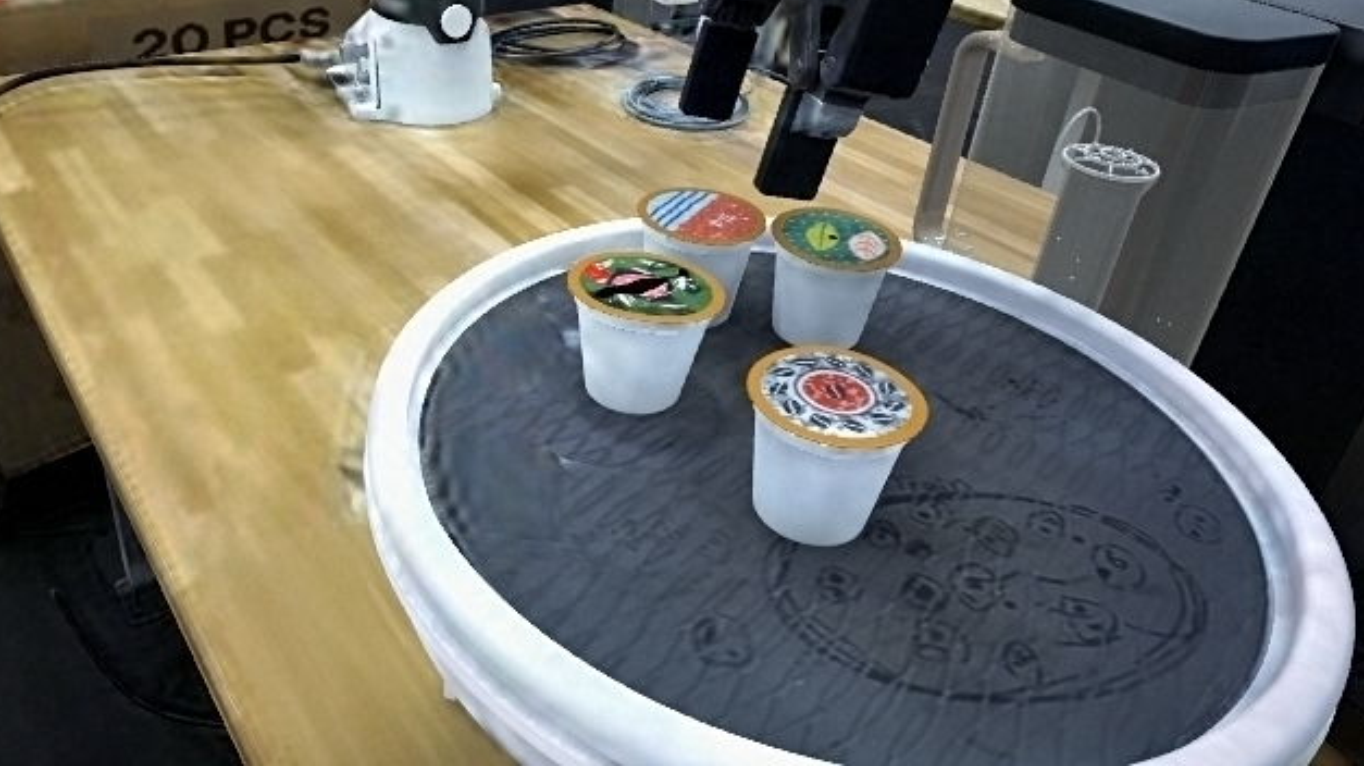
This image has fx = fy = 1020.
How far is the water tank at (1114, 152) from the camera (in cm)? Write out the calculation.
Actual size ~ 16.3 cm
Endpoints: (948, 79), (1257, 216)
Size in the image = sqrt((1257 - 948)**2 + (216 - 79)**2) = 338 px
Distance = focal length * actual size / size in the image = 1020 * 16.3 / 338 = 49.2 cm
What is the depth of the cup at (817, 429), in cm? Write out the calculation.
Actual size ~ 5.9 cm
Endpoints: (763, 520), (863, 354)
Size in the image = sqrt((863 - 763)**2 + (520 - 354)**2) = 194 px
Distance = focal length * actual size / size in the image = 1020 * 5.9 / 194 = 31.0 cm
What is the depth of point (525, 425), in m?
0.349
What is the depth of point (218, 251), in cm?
84.5
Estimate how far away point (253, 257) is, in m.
0.838
